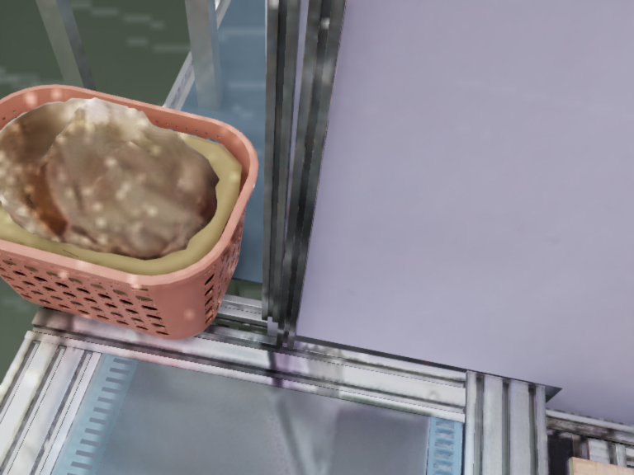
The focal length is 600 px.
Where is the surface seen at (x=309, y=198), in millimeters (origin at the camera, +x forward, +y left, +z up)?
(462, 6, 30)

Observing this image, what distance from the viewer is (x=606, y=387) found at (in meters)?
0.663

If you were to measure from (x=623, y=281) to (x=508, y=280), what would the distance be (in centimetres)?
9.3

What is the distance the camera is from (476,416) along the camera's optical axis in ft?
2.184

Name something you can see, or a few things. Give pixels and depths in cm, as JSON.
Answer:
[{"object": "basket", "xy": [183, 312], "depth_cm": 60.7}]

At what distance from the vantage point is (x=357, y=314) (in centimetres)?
63.2

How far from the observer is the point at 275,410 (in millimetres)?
643

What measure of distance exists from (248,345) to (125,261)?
0.202 metres

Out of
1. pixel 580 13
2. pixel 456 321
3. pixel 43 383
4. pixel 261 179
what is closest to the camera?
pixel 580 13

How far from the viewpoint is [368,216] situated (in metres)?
0.497

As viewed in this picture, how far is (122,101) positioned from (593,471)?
642 millimetres

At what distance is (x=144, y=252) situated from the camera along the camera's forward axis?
544 mm

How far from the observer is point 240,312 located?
0.747 meters

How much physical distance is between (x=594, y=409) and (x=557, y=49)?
0.521 meters

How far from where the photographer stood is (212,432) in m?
0.624

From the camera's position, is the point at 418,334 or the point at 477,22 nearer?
the point at 477,22

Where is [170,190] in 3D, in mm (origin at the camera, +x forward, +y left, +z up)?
(550, 135, 44)

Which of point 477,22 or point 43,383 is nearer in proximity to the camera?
point 477,22
